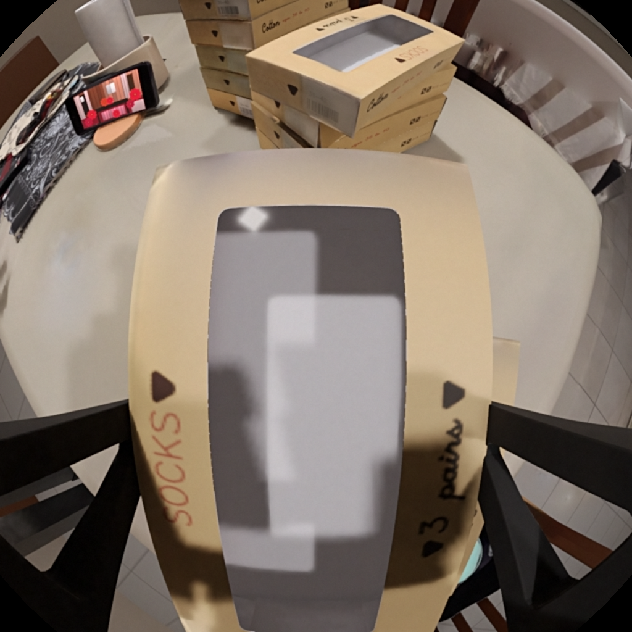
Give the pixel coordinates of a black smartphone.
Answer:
(115, 93)

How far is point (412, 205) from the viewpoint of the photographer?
0.066 m

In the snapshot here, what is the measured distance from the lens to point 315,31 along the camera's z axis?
0.444 feet

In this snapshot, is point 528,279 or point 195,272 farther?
point 528,279

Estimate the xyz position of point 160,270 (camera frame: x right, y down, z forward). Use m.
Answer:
(-0.040, -0.012, 0.064)

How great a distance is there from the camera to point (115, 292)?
24.8 centimetres

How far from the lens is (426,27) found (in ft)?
0.468

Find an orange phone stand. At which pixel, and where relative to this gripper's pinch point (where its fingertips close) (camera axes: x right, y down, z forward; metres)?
(117, 133), offset (-0.285, -0.295, 0.201)

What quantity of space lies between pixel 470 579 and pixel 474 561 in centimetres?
10.1

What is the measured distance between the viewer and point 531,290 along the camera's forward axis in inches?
9.73

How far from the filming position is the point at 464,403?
2.40 inches

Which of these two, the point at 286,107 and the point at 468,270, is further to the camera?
the point at 286,107

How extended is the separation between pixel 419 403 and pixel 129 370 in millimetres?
73

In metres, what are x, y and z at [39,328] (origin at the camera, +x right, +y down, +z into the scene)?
(-0.363, 0.016, 0.242)

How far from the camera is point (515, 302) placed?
0.803 feet

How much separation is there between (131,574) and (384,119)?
1965mm

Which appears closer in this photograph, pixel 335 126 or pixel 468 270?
pixel 468 270

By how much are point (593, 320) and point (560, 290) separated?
145.8cm

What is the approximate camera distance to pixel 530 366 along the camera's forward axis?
0.234 meters
